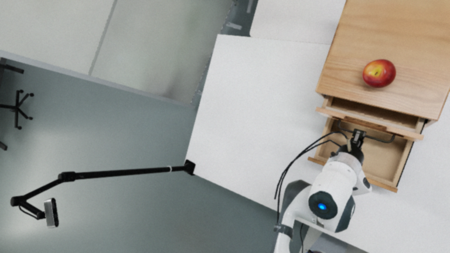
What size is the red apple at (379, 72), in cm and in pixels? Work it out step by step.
Real span ≈ 8.0 cm
Endpoints: (379, 59), (379, 88)
Apparent span = 88 - 59 = 29 px
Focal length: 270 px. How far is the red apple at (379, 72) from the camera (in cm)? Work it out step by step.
Distance from the camera = focal length · real span / apparent span = 270 · 8.0 / 29 = 74.5 cm
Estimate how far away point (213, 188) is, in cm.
233.8
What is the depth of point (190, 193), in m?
2.462
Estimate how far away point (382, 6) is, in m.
0.807
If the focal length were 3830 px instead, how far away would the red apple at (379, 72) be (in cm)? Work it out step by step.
Distance from the camera = focal length · real span / apparent span = 3830 · 8.0 / 29 = 1056.6 cm
